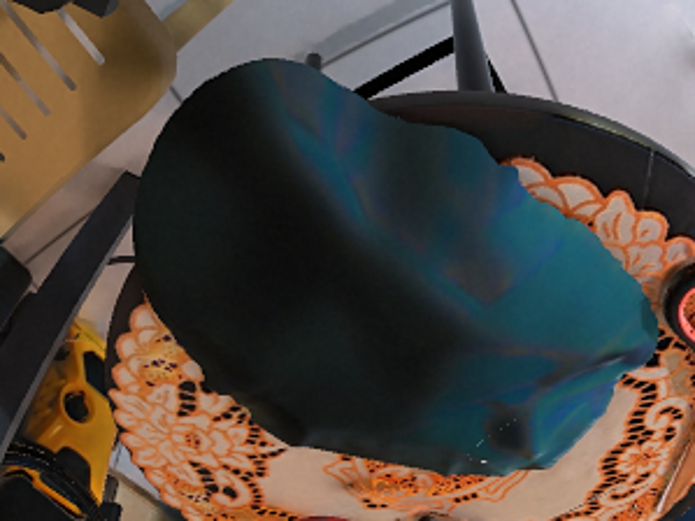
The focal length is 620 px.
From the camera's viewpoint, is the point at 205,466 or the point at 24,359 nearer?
the point at 205,466

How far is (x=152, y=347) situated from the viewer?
327 mm

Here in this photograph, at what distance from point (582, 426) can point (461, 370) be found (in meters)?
0.091

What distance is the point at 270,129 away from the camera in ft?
0.804

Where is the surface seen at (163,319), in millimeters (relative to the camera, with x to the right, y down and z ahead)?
(-95, 28, 309)

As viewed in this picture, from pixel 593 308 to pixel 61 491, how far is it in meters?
0.955

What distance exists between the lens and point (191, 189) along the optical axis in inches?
10.36

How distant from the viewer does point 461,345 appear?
29.9cm

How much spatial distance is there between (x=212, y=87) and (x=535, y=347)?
195 millimetres

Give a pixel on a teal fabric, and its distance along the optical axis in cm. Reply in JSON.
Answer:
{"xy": [410, 268], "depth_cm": 27.6}

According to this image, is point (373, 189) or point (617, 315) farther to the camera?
point (617, 315)

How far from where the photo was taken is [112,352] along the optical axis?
334 mm

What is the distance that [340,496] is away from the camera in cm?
39.7

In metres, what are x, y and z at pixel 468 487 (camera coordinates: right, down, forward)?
(0.078, 0.149, 0.382)

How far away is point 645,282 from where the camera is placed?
0.278 metres

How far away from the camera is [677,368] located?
0.309m

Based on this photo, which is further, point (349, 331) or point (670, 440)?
point (670, 440)

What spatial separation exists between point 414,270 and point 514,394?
9.7cm
